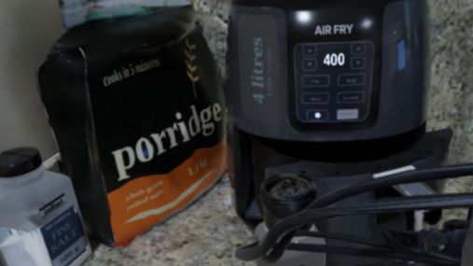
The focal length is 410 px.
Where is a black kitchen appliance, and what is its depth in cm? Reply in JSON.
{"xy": [360, 76], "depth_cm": 43.4}
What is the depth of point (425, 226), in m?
0.378
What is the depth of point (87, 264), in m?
0.555
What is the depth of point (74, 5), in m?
0.499
